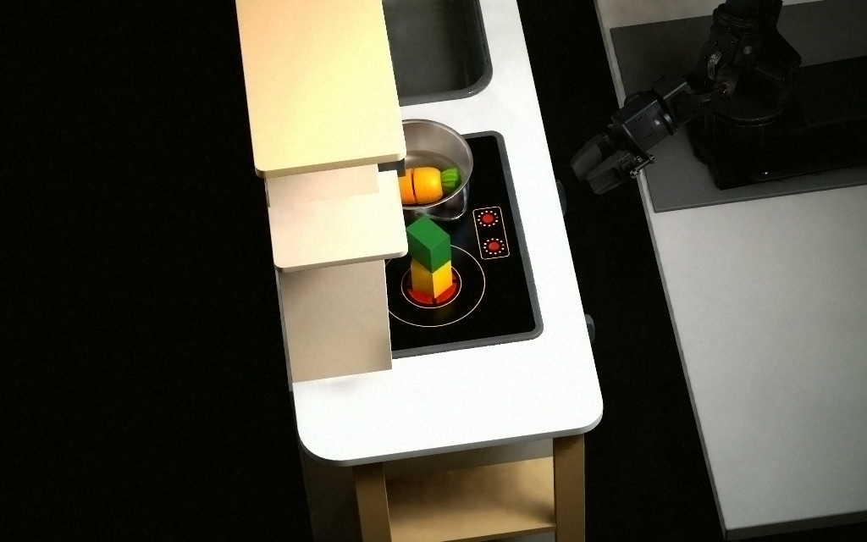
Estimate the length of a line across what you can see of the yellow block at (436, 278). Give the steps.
Physical size: about 4.2 cm
Endpoints: (411, 277), (452, 280)
Apparent size = sqrt((452 - 411)^2 + (280 - 277)^2) = 41 px
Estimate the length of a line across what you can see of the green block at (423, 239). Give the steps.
Physical size: about 5.5 cm
Endpoints: (408, 226), (448, 261)
Apparent size = sqrt((448 - 408)^2 + (261 - 226)^2) = 53 px
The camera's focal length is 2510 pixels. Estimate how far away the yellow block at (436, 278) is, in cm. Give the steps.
Depth = focal length * physical size / apparent size = 2510 * 4.2 / 41 = 257.1 cm
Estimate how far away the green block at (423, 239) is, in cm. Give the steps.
Depth = focal length * physical size / apparent size = 2510 * 5.5 / 53 = 260.5 cm
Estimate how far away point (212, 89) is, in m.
3.46
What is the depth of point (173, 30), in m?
3.54
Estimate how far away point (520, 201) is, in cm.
258.9
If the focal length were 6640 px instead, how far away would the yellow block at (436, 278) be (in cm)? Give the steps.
Depth = focal length * physical size / apparent size = 6640 * 4.2 / 41 = 680.2 cm
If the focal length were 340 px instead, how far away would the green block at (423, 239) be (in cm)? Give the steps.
Depth = focal length * physical size / apparent size = 340 * 5.5 / 53 = 35.3 cm
